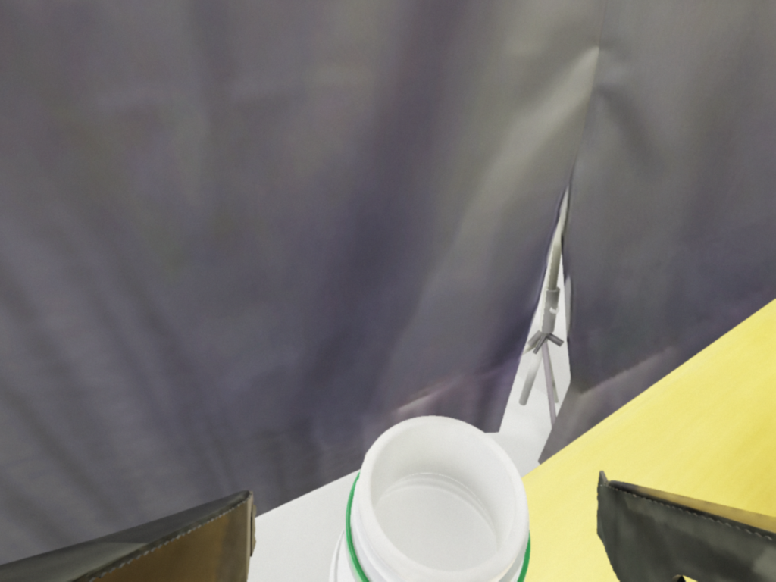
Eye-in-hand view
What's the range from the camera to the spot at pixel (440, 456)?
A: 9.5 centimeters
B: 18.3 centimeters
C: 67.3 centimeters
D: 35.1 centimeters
A
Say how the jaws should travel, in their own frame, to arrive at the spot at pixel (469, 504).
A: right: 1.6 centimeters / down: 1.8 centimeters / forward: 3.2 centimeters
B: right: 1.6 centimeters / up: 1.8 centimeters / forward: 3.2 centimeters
A
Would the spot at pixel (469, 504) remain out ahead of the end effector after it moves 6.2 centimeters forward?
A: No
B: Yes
A
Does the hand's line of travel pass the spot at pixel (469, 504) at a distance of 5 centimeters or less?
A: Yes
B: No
A
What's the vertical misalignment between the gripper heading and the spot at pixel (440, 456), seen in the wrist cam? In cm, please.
up: 0.3 centimeters
